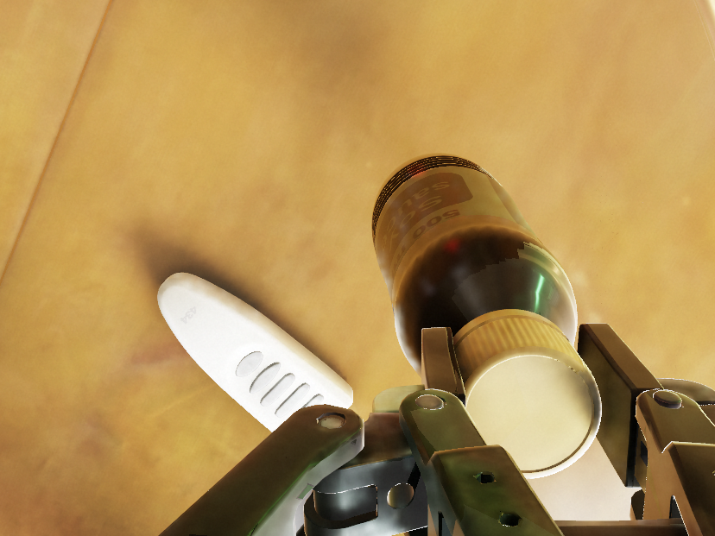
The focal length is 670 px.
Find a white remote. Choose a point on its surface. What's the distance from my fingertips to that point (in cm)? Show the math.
Where the fingertips would meet: at (507, 364), depth ≈ 16.9 cm
White remote: at (221, 335), depth ≈ 38.0 cm
Forward = object depth - fingertip depth = 38.0 - 16.9 = 21.1 cm
Right of the fingertips ≈ -12.4 cm
Down from the fingertips ≈ 2.8 cm
Total distance = √(forward² + right² + down²) = √(21.1² + (-12.4)² + 2.8²) = 24.6 cm
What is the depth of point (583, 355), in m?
0.163
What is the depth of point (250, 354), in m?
0.385
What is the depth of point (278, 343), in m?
0.386
